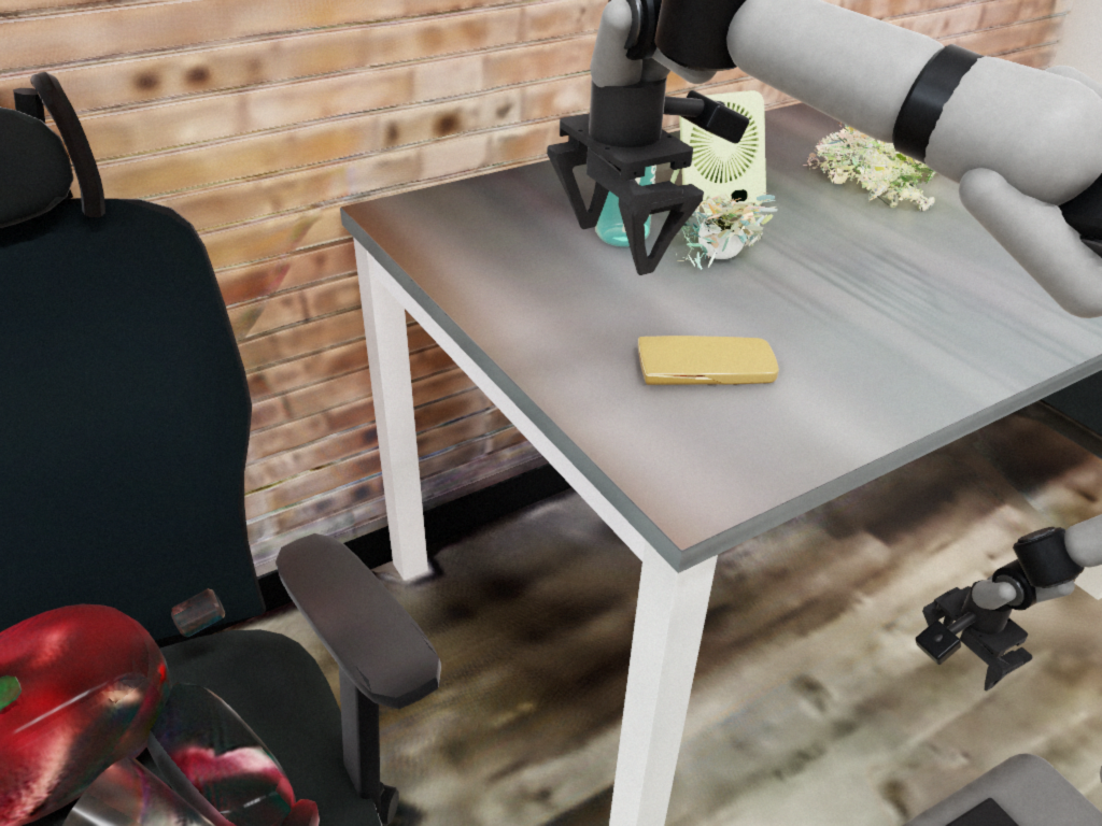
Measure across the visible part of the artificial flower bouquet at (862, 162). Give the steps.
Physical span ≈ 20.2 cm
Edge pixels: (822, 141), (935, 201)
Span in pixels = √((935 − 822)² + (201 − 141)²) = 128 px
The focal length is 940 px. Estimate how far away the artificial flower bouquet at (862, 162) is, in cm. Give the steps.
Depth = focal length × physical span / span in pixels = 940 × 20.2 / 128 = 148.3 cm
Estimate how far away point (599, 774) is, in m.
1.50
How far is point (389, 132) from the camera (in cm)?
137.1
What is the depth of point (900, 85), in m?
0.52
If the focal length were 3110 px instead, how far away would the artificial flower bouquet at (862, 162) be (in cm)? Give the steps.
Depth = focal length × physical span / span in pixels = 3110 × 20.2 / 128 = 490.8 cm
